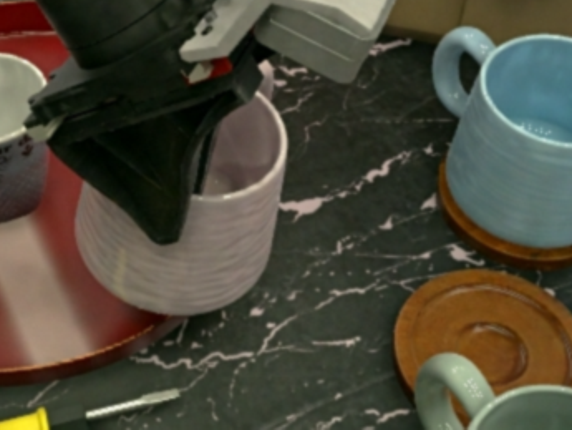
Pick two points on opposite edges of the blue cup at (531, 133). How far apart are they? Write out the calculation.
Real size: about 12.6 cm
Edges: (521, 245), (541, 35)
Size in the image = sqrt((541 - 521)^2 + (245 - 35)^2) = 211 px
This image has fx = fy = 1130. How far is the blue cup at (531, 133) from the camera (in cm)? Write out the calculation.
Distance = focal length * real size / size in the image = 1130 * 12.6 / 211 = 67.5 cm
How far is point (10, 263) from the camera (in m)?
0.669
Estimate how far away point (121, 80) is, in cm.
44.0
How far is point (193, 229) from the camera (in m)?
0.525
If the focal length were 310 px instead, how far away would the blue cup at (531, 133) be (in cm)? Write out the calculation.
Distance = focal length * real size / size in the image = 310 * 12.6 / 211 = 18.5 cm
